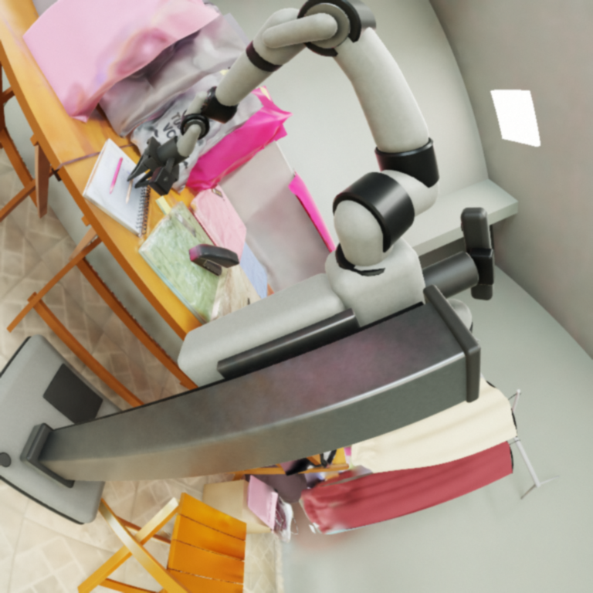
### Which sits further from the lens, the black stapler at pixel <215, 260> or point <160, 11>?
the black stapler at pixel <215, 260>

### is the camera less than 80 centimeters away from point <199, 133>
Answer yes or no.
yes

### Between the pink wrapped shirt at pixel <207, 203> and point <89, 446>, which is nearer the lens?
point <89, 446>

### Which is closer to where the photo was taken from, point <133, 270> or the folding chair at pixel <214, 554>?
point <133, 270>

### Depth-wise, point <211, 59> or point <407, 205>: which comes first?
point <407, 205>

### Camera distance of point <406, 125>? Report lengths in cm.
30.4 centimeters

